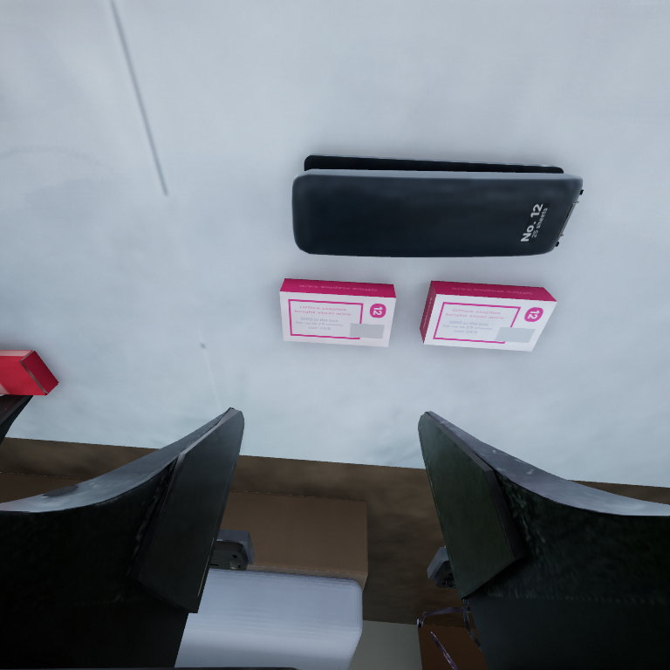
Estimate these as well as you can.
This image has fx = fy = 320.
Query: Estimate the camera's range to the black stapler at column 321, row 208. (in m) Round it.
Result: 0.12 m
Query: Checking: how far is the spot at column 432, row 611 from my camera right now, in m? Round it.
Result: 0.47 m
Query: Report the point-to-point distance between the black stapler at column 321, row 208 and the staple box at column 516, row 310. (in m) Round it.
Result: 0.13 m
Query: Need depth of the staple box at column 516, row 310 from the camera. (in m) Round it.
Result: 0.18 m
Query: Check if the spot at column 290, row 609 is closer to camera than the spot at column 201, row 648. Write 1 for yes and 0 for no.
Result: 1
